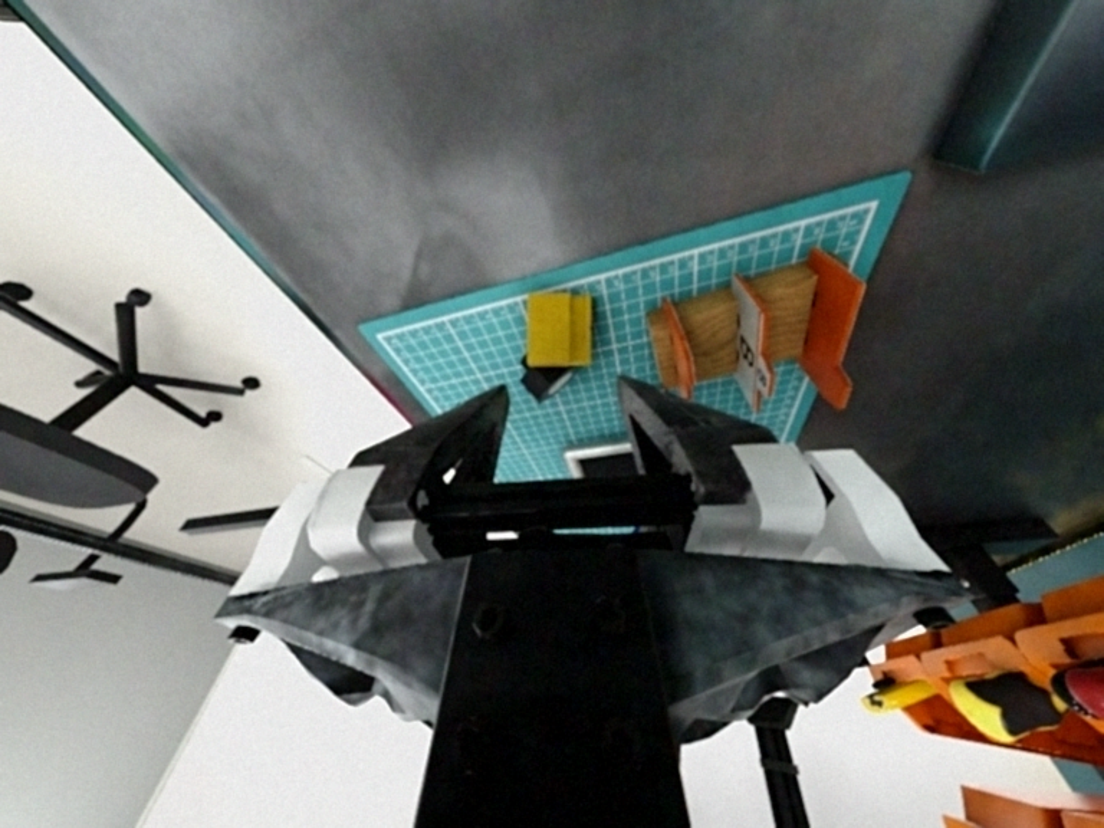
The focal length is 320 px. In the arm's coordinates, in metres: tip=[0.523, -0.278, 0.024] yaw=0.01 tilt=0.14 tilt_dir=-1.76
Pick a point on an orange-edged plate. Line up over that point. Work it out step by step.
Orange-edged plate: at (837, 327)
Where the gripper would land: (561, 342)
Error right in the picture ≈ 0.134 m
Error up in the picture ≈ 0.007 m
Picture right, in the arm's axes = (cos(yaw), sin(yaw)) = (cos(0.01), sin(0.01)) = (1.000, 0.010)
Picture up, in the arm's axes = (-sin(yaw), cos(yaw)) = (-0.010, 1.000)
Move = error right × picture right + error up × picture up = 0.134 × (1.000, 0.010) + 0.007 × (-0.010, 1.000) = (0.134, 0.008) m
Goal = tip + move = (0.523, -0.278) + (0.134, 0.008) = (0.657, -0.270) m
Length of the move = √(0.134² + 0.008²) = 0.134 m
Lined up before the move (within 0.02 m)? 0.134 ≥ 0.02, so no
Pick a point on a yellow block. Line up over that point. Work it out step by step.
Yellow block: at (551, 315)
Where the gripper would land: (561, 342)
Error right in the picture ≈ -0.005 m
Error up in the picture ≈ 0.010 m
Picture right, in the arm's axes = (cos(yaw), sin(yaw)) = (cos(0.01), sin(0.01)) = (1.000, 0.010)
Picture up, in the arm's axes = (-sin(yaw), cos(yaw)) = (-0.010, 1.000)
Move = error right × picture right + error up × picture up = -0.005 × (1.000, 0.010) + 0.010 × (-0.010, 1.000) = (-0.005, 0.010) m
Goal = tip + move = (0.523, -0.278) + (-0.005, 0.010) = (0.518, -0.268) m
Length of the move = √((-0.005)² + 0.010²) = 0.011 m
Lined up before the move (within 0.02 m)? 0.011 < 0.02, so yes
